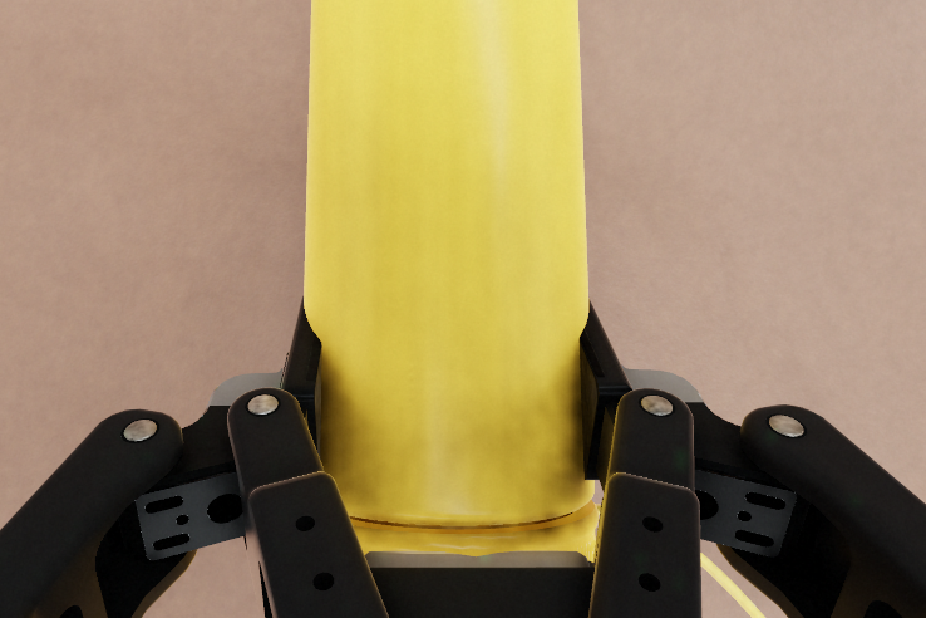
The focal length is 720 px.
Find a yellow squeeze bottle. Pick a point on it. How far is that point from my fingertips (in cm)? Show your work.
Where the fingertips would meet: at (441, 320), depth ≈ 16.7 cm
Yellow squeeze bottle: at (492, 131), depth ≈ 13.3 cm
Forward = object depth − fingertip depth = 13.3 − 16.7 = -3.4 cm
Right of the fingertips ≈ 0.7 cm
Down from the fingertips ≈ -3.9 cm
Total distance = √(forward² + right² + down²) = √((-3.4)² + 0.7² + (-3.9)²) = 5.2 cm
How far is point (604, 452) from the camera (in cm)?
12.7
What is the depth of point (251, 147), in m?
0.237
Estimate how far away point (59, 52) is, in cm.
24.1
